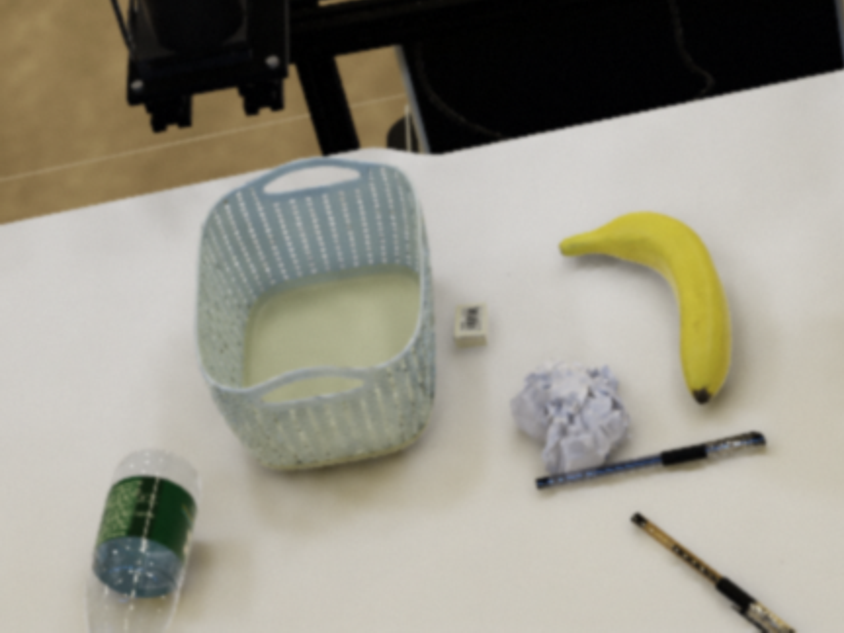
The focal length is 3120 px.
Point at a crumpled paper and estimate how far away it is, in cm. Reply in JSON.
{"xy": [567, 403], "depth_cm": 202.7}
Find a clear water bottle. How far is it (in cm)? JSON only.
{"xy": [149, 571], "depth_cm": 195.9}
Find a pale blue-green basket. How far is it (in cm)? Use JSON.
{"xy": [376, 333], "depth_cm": 215.9}
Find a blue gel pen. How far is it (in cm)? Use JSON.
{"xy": [676, 454], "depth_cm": 202.0}
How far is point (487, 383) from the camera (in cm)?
210.9
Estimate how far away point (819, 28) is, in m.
2.76
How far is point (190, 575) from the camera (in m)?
2.02
